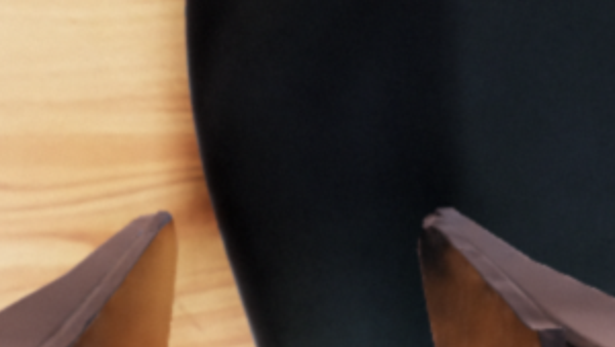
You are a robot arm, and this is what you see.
[request] How far is point (74, 237) from where the picture was taken?
A. 72 cm
B. 16 cm
C. 34 cm
D. 8 cm
[reply] B.
[request] How distant is point (345, 35) from point (74, 237)?
A. 7 cm
B. 11 cm
C. 18 cm
[reply] A.
[request] Quick one: depth of point (345, 35)?
A. 31 cm
B. 14 cm
C. 65 cm
[reply] B.
[request] In terms of depth, which comes first from the camera: point (216, 56) or point (193, 286)?
A. point (216, 56)
B. point (193, 286)
[reply] A.
[request] What's the distance from my viewpoint to point (607, 140)?
A. 29 cm
B. 5 cm
C. 9 cm
D. 16 cm
[reply] D.
